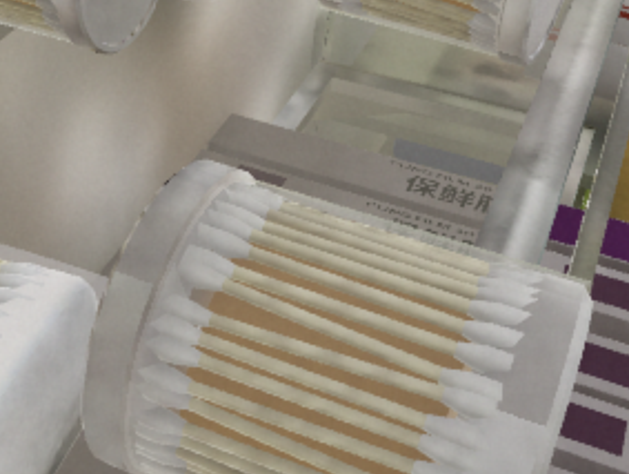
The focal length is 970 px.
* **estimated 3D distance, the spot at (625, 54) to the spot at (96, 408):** 84.9 centimeters
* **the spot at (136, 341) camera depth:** 15.2 centimeters
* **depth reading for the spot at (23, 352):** 15.8 centimeters
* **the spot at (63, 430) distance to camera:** 17.9 centimeters
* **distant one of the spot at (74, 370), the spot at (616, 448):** The spot at (616, 448)
